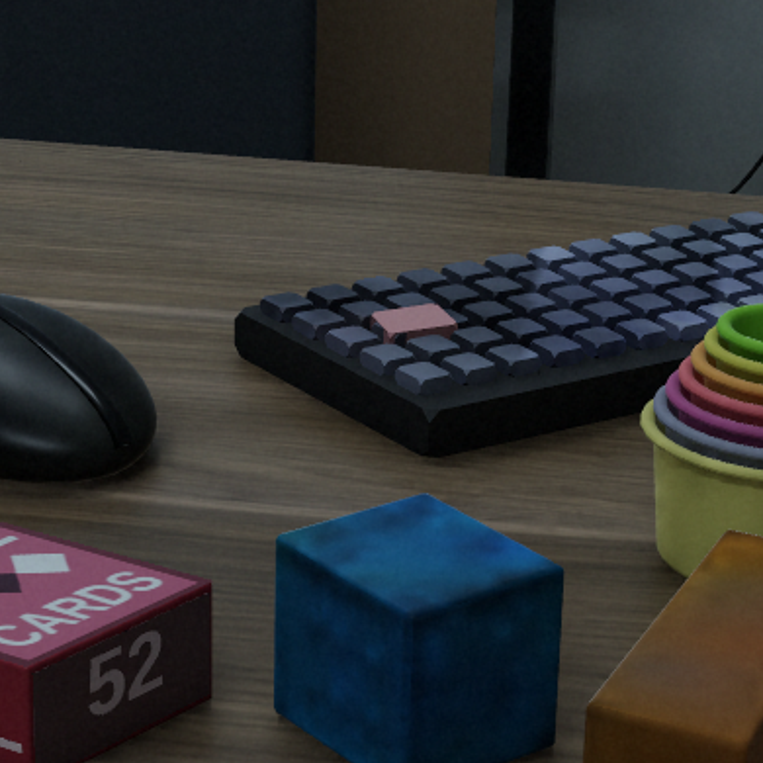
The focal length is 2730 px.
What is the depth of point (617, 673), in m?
0.623
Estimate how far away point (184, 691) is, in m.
0.705
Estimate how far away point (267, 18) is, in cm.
170.9
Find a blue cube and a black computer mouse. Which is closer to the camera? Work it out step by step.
Blue cube: at (433, 613), depth ≈ 65.4 cm
Black computer mouse: at (18, 374), depth ≈ 85.2 cm
Comparison: 65.4 < 85.2
Answer: blue cube
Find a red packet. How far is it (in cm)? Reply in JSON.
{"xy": [24, 658], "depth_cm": 66.0}
